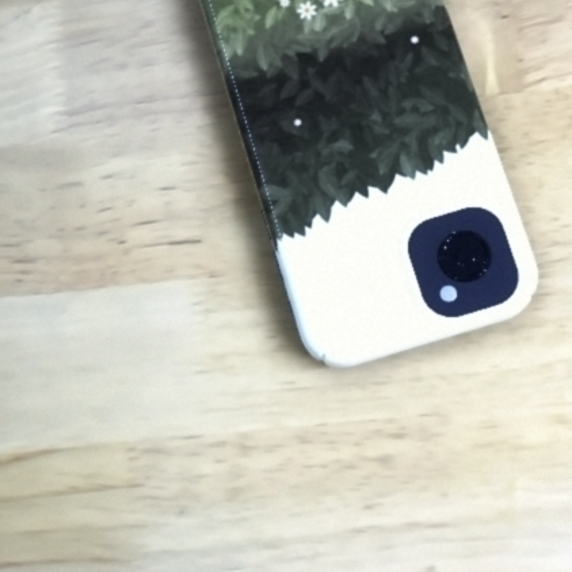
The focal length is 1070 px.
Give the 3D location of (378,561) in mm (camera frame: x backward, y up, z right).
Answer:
(-318, -83, 28)

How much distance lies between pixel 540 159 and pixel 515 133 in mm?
12

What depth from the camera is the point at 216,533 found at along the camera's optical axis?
1.062 ft

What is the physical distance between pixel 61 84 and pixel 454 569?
0.20 meters

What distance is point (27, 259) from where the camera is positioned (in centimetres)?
35.1

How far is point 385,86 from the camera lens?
344 mm

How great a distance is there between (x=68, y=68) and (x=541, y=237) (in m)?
0.17

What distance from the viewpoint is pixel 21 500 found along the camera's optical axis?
0.33 m

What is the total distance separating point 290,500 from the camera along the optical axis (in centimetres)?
32.4

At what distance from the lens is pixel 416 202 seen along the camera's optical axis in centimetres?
33.3

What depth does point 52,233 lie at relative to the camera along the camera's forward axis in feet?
1.16

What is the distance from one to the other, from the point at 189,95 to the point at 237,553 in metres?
0.15

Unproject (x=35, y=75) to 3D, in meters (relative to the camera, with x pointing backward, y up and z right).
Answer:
(-0.367, 0.070, -0.084)

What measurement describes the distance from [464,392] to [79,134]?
0.15 m

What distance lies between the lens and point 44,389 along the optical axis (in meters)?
0.34

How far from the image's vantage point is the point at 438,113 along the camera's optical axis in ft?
1.12

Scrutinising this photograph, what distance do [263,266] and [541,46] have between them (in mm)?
115

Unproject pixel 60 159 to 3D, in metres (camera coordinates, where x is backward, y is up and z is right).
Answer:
(-0.358, 0.042, -0.074)
